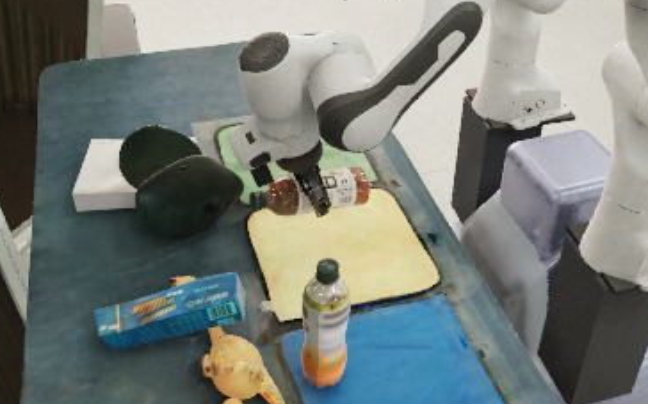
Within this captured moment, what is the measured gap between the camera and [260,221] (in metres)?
1.389

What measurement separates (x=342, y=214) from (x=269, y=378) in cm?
38.7

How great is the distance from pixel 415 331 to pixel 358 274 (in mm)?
151

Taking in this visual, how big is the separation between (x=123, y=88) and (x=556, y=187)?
0.993m

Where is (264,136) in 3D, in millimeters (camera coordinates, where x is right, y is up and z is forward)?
(-81, 93, 1056)

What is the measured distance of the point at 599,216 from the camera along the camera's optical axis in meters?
1.254

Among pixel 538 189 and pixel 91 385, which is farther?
pixel 538 189

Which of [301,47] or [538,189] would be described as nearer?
[301,47]

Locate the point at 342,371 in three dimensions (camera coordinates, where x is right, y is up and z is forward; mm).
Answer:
(30, -240, 1103)

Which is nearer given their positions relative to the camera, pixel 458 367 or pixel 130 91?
pixel 458 367

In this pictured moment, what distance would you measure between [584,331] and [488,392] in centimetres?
34.5

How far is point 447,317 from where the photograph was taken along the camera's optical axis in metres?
1.201

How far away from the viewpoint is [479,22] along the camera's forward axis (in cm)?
89.2

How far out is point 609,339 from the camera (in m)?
1.345

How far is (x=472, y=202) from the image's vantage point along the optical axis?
1784 mm

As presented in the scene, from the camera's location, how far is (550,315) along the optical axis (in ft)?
4.826

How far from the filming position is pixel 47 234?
1.376m
